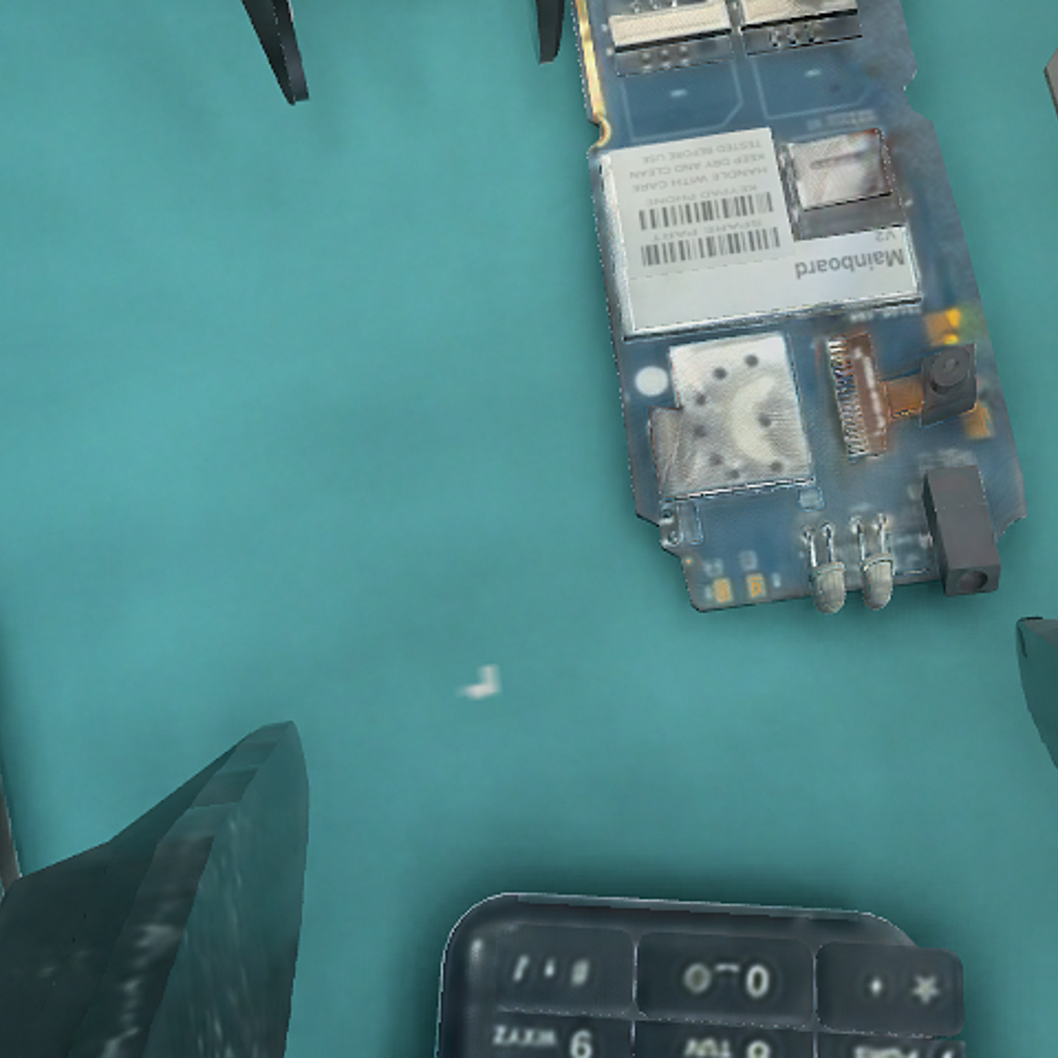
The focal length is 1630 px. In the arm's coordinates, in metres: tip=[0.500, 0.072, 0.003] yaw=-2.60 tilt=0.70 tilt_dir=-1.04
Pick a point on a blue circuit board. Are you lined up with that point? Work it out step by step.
Blue circuit board: pixel (805, 230)
Where the gripper would land if it went straight down: (658, 841)
Offset right in the picture ≈ 0.032 m
Offset up in the picture ≈ 0.080 m
Picture right, in the arm's axes = (cos(yaw), sin(yaw)) = (cos(-2.60), sin(-2.60)) = (-0.857, -0.516)
Picture up, in the arm's axes = (-sin(yaw), cos(yaw)) = (0.516, -0.857)
Move = offset right * picture right + offset up * picture up = 0.032 * (-0.857, -0.516) + 0.080 * (0.516, -0.857) = (0.014, -0.085) m
New position = tip + move = (0.500, 0.072) + (0.014, -0.085) = (0.514, -0.013) m
Length of the move = sqrt(0.014^2 + (-0.085)^2) = 0.086 m
Lined up (within 0.02 m)? 0.086 >= 0.02, so no
